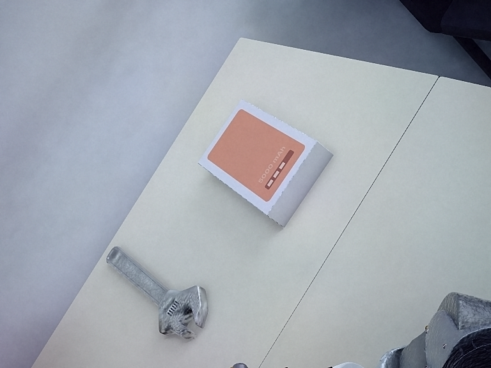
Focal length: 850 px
**What gripper opening do I need for the orange white phone box? Answer in centimeters.**
10.0 cm

**Length of the straight line joining the orange white phone box @ (263, 176) and the silver adjustable wrench @ (178, 315)? Answer in centimeters.**
19.0 cm

